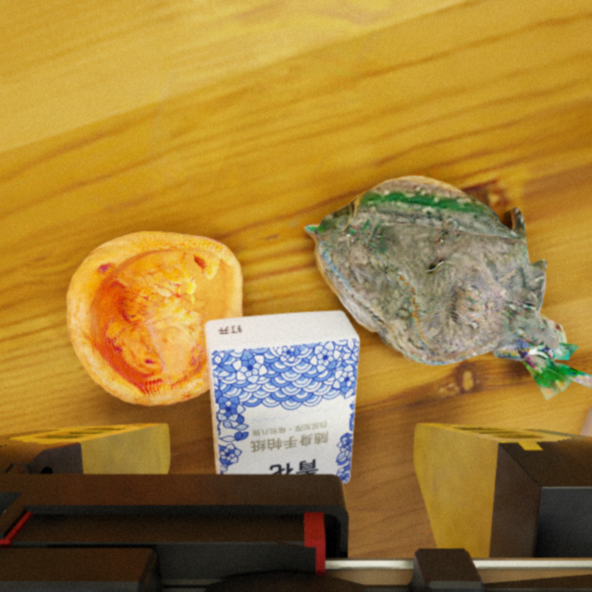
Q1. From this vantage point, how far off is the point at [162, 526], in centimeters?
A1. Roughly 7.0 centimeters.

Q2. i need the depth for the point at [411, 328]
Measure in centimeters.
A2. That's 14.0 centimeters.

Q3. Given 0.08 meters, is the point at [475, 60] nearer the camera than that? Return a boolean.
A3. false

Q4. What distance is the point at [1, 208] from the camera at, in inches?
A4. I'd estimate 5.8 inches.

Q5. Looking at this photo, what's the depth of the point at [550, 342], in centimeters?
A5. I'd say 14.9 centimeters.

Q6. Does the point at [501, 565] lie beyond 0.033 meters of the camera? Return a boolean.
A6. true

